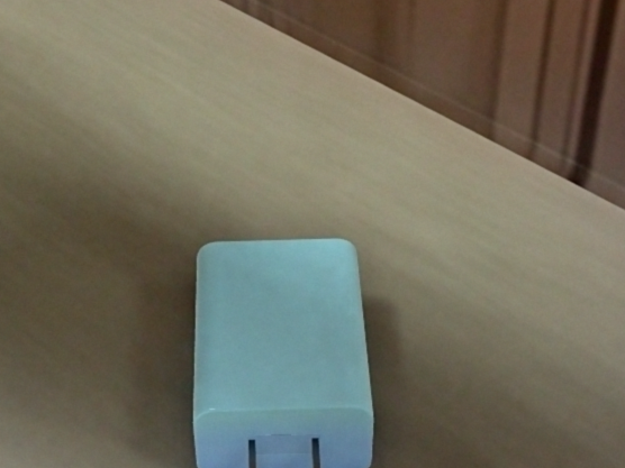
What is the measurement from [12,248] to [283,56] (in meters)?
0.103

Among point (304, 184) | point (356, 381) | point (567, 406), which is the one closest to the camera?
point (356, 381)

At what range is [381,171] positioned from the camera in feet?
1.159

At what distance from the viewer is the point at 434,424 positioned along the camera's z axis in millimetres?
294

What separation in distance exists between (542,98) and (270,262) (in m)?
0.136

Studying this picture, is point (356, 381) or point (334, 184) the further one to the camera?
point (334, 184)

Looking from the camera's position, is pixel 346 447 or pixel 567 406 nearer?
pixel 346 447

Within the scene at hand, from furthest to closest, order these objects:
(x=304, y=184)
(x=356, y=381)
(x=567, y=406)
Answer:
(x=304, y=184), (x=567, y=406), (x=356, y=381)

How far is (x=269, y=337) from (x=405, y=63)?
0.567 feet

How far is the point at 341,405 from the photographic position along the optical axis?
26.8 centimetres

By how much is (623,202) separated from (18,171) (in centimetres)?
17.4

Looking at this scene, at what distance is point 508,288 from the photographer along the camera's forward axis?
1.060 ft

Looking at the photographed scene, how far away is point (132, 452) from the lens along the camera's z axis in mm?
288

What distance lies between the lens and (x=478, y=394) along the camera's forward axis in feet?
0.985

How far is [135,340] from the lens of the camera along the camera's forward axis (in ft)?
1.019

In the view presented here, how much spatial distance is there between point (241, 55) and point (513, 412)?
5.67 inches

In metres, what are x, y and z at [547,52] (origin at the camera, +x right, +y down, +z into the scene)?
(0.067, -0.052, 0.388)

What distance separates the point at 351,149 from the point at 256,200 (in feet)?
0.103

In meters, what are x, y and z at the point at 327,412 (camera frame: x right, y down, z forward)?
(0.003, 0.035, 0.268)

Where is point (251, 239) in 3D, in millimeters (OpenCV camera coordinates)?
(-15, 1, 335)

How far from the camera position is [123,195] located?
346mm

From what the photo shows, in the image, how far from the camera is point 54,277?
32.5cm
